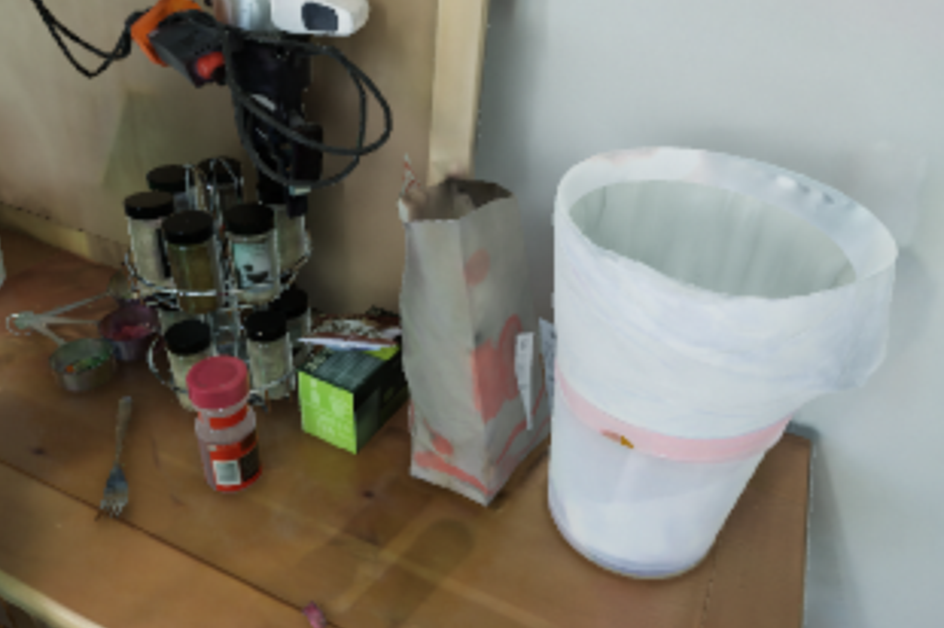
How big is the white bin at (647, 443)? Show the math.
Actual size ≈ 31.9 cm
Edges: (719, 530), (727, 156)
Size in the image = √((727 - 719)² + (530 - 156)²) = 374 px
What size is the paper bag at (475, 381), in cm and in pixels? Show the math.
Actual size ≈ 31.3 cm
Edges: (459, 180), (486, 505)
Size in the image = √((486 - 459)² + (505 - 180)²) = 326 px
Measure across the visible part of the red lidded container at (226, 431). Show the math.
Actual size ≈ 5.0 cm
Edges: (201, 451), (258, 439)
Size in the image = √((258 - 201)² + (451 - 439)²) = 58 px
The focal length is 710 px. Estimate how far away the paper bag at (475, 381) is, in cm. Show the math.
Distance = focal length × actual size / size in the image = 710 × 31.3 / 326 = 68.2 cm
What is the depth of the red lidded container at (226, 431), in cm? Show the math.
Distance = focal length × actual size / size in the image = 710 × 5.0 / 58 = 61.2 cm
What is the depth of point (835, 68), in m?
0.635
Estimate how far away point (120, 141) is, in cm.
87.0
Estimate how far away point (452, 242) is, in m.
0.561
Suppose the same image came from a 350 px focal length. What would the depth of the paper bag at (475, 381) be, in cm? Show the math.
Distance = focal length × actual size / size in the image = 350 × 31.3 / 326 = 33.6 cm
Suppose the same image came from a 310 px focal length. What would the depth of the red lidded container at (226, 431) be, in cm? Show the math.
Distance = focal length × actual size / size in the image = 310 × 5.0 / 58 = 26.7 cm
